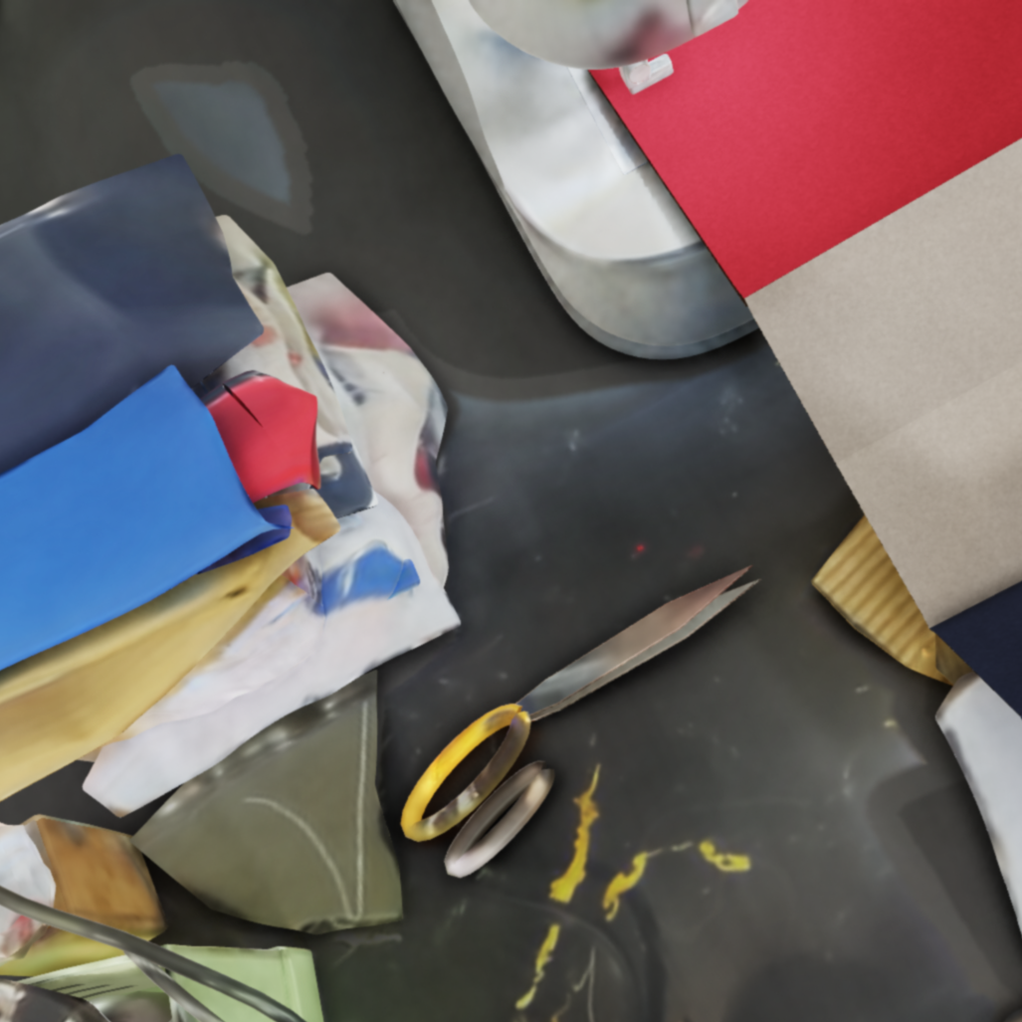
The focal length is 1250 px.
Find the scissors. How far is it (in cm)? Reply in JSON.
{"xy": [651, 632], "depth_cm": 50.8}
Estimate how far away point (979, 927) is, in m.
0.45
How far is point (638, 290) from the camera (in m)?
0.49
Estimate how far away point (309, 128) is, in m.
0.67
